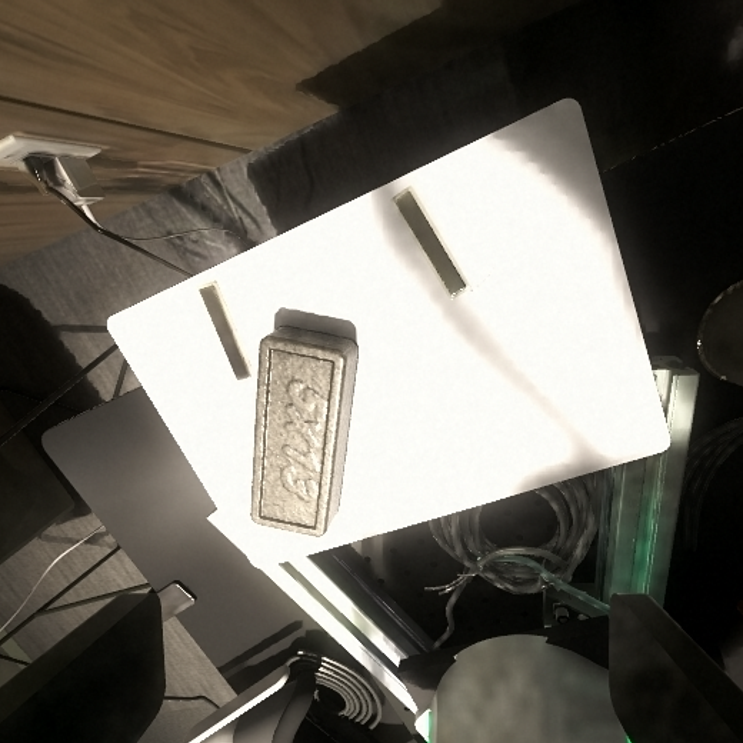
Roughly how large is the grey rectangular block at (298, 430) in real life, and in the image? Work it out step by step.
Physical size ~ 13.0 cm
Edge pixels: (286, 531), (311, 330)
Size in the image = sqrt((311 - 286)**2 + (531 - 330)**2) = 203 px
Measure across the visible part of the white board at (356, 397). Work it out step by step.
Physical size ~ 30.1 cm
Edge pixels: (197, 474), (625, 268)
Size in the image = sqrt((625 - 197)**2 + (474 - 268)**2) = 475 px
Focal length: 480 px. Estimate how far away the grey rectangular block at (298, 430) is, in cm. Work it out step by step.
Depth = focal length * physical size / size in the image = 480 * 13.0 / 203 = 30.7 cm
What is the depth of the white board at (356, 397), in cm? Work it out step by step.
Depth = focal length * physical size / size in the image = 480 * 30.1 / 475 = 30.4 cm
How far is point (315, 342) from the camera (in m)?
0.271
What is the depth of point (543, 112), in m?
0.238
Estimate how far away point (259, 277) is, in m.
0.284
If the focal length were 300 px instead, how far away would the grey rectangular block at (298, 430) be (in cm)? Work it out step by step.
Depth = focal length * physical size / size in the image = 300 * 13.0 / 203 = 19.2 cm
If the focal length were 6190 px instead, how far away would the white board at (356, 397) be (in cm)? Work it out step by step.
Depth = focal length * physical size / size in the image = 6190 * 30.1 / 475 = 392.3 cm
